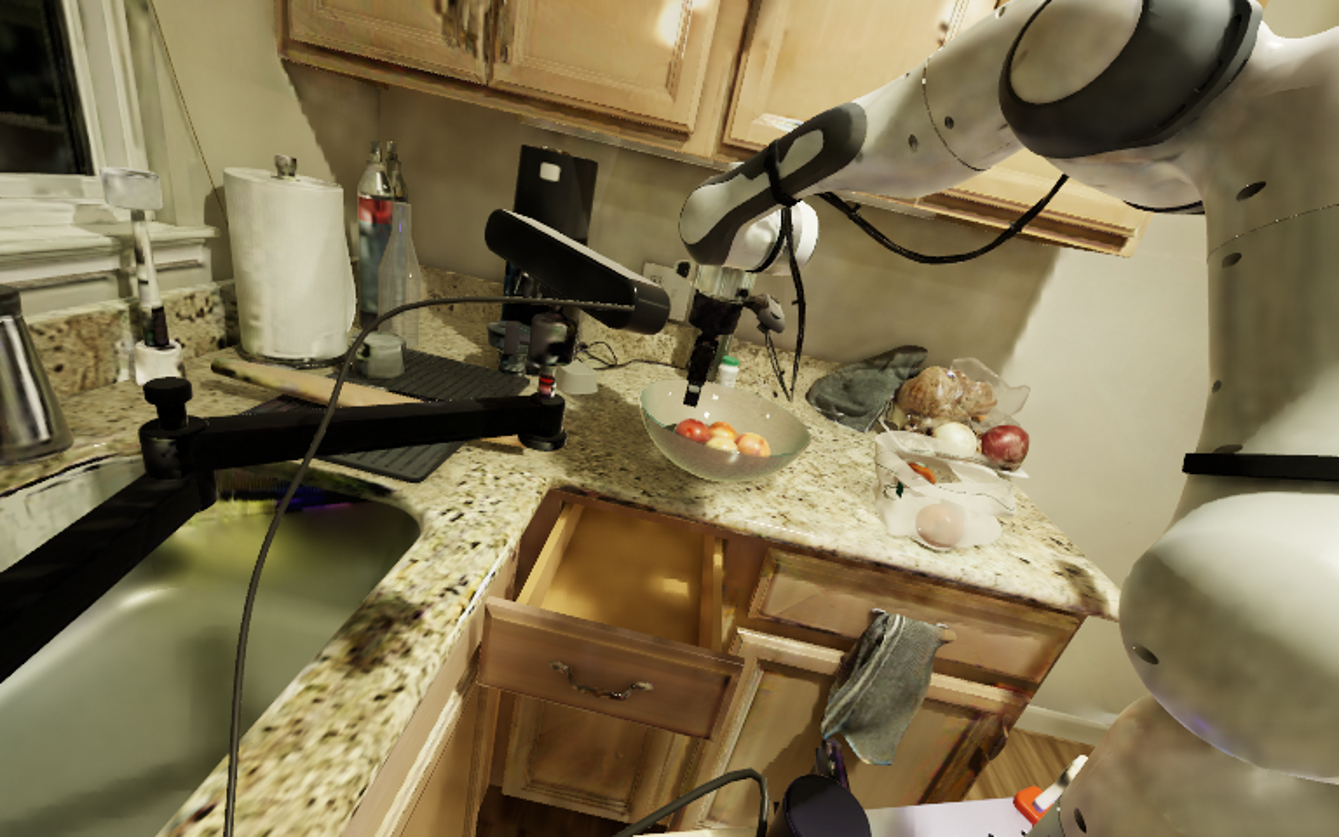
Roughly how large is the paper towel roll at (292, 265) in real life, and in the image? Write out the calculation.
Real size ≈ 28.9 cm
Opposite edges: (283, 179), (303, 362)
Size in the image = √((303 - 283)² + (362 - 179)²) = 184 px
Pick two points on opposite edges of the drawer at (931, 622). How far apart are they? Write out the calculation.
Real size ≈ 49.5 cm
Opposite edges: (756, 582), (1059, 651)
Size in the image = √((1059 - 756)² + (651 - 582)²) = 311 px
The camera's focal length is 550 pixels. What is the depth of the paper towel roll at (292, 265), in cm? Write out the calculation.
Distance = focal length × real size / size in the image = 550 × 28.9 / 184 = 86.4 cm
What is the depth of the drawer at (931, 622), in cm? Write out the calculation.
Distance = focal length × real size / size in the image = 550 × 49.5 / 311 = 87.5 cm
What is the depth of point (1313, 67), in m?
0.266
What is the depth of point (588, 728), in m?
1.054
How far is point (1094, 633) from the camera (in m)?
1.611
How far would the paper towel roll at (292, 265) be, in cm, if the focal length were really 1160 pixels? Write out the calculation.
Distance = focal length × real size / size in the image = 1160 × 28.9 / 184 = 182.2 cm
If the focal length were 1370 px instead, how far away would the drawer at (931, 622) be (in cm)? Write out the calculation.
Distance = focal length × real size / size in the image = 1370 × 49.5 / 311 = 218.1 cm
